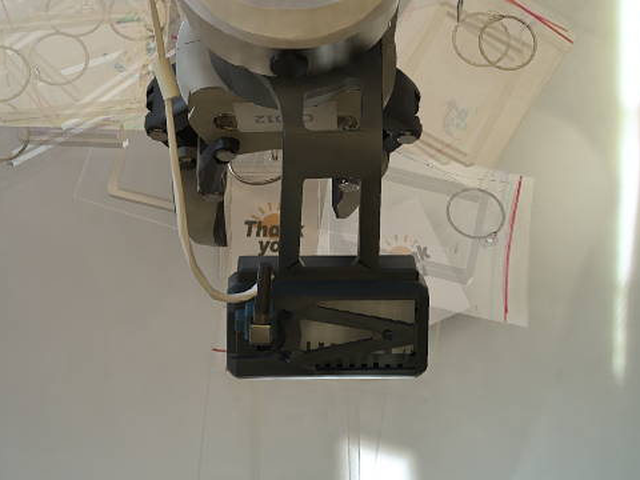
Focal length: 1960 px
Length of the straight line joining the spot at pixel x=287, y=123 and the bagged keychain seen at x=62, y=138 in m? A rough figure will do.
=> 0.17 metres
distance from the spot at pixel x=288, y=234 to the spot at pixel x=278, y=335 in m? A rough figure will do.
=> 0.03 metres
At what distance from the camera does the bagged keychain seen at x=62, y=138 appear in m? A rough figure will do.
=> 0.78 metres
